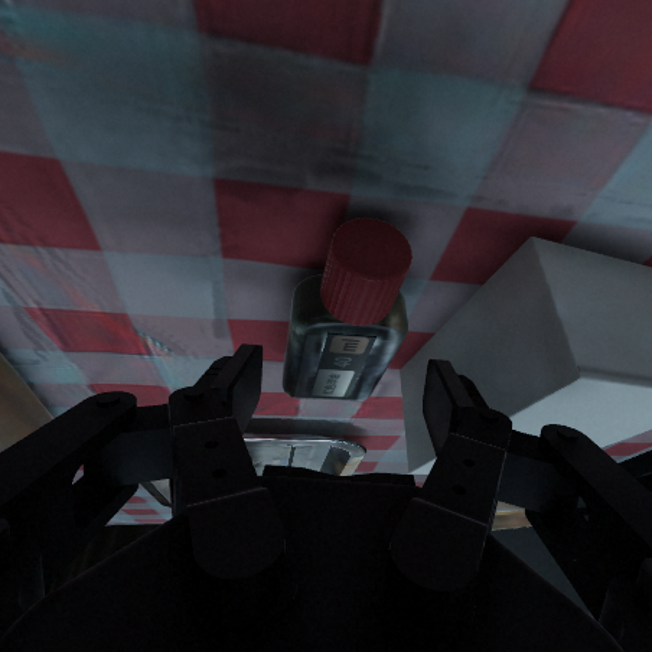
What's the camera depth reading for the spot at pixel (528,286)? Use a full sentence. Measured from the camera, the spot at pixel (528,286) is 14.2 cm away.
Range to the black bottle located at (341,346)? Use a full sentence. The image puts the black bottle located at (341,346) at a depth of 16.3 cm.
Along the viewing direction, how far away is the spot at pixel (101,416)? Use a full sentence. The spot at pixel (101,416) appears at a camera distance of 10.4 cm.
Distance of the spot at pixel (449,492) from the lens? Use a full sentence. The distance between the lens and the spot at pixel (449,492) is 7.6 cm.
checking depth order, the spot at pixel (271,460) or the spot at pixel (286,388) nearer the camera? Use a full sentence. In the depth comparison of the spot at pixel (271,460) and the spot at pixel (286,388), the closer one is the spot at pixel (286,388).
